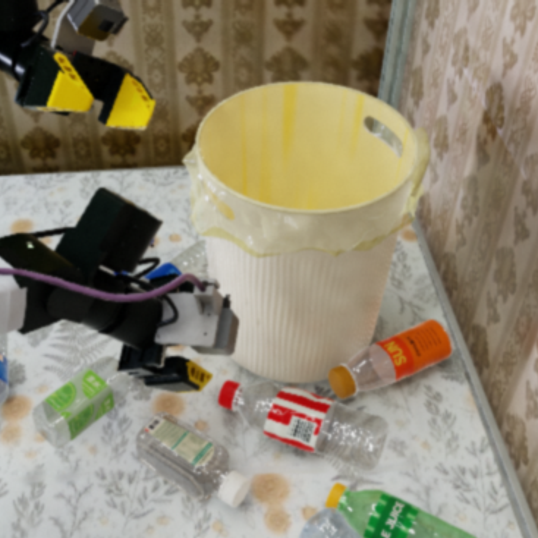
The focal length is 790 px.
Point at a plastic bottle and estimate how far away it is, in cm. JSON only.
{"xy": [320, 436], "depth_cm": 91.7}
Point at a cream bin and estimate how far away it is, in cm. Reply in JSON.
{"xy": [298, 295], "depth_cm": 90.2}
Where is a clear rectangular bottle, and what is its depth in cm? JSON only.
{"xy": [186, 449], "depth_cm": 89.3}
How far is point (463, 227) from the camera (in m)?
1.073
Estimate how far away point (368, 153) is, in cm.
100.2
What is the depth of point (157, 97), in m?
1.349
